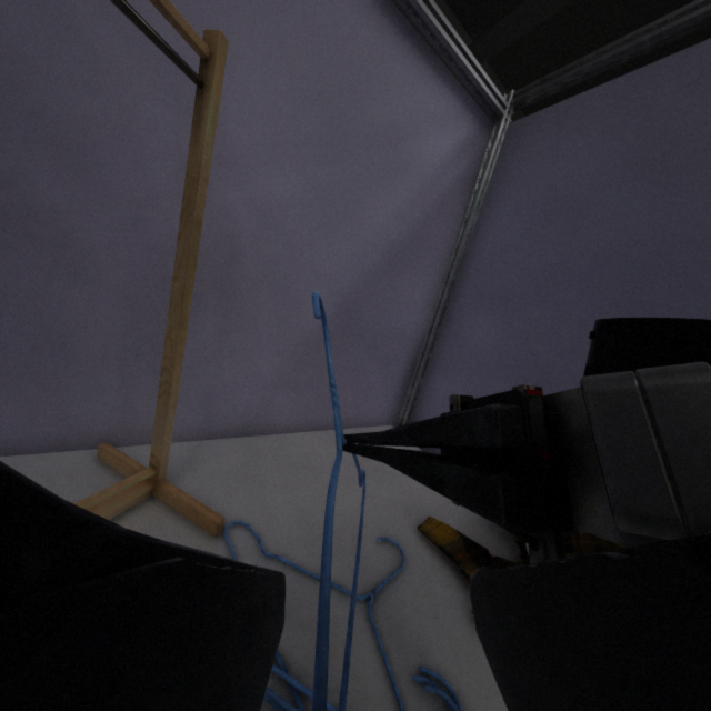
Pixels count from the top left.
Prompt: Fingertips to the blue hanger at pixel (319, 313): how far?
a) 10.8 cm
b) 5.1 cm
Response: a)

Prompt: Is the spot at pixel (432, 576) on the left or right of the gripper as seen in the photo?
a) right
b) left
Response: a)

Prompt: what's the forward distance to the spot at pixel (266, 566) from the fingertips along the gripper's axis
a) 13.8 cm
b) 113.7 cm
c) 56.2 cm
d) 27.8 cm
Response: d)

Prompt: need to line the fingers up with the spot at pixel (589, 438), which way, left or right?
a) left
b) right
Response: b)

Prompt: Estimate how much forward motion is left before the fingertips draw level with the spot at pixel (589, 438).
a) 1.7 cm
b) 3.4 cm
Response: b)

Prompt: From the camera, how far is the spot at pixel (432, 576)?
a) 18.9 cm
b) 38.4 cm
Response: b)

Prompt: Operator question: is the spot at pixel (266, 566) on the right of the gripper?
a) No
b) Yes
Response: a)

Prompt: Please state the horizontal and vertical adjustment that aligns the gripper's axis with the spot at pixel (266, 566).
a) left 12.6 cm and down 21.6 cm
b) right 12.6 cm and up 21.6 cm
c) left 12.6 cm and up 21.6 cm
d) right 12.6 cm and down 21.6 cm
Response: a)

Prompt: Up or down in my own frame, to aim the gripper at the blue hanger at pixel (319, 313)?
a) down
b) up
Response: b)

